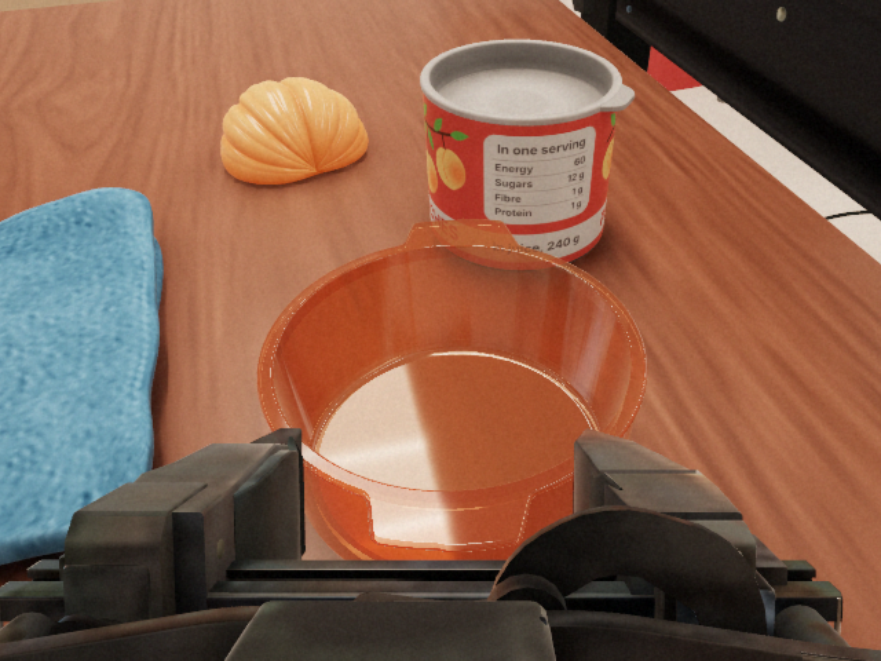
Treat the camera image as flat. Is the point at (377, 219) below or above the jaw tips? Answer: above
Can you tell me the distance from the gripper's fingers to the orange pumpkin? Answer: about 20.7 cm
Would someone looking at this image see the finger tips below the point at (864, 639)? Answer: no
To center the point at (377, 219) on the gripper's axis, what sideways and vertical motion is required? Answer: 3.2 cm left, 6.0 cm up
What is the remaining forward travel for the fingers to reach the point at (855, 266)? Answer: about 12.5 cm
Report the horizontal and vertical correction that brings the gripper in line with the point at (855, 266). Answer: 13.6 cm right, 4.2 cm up
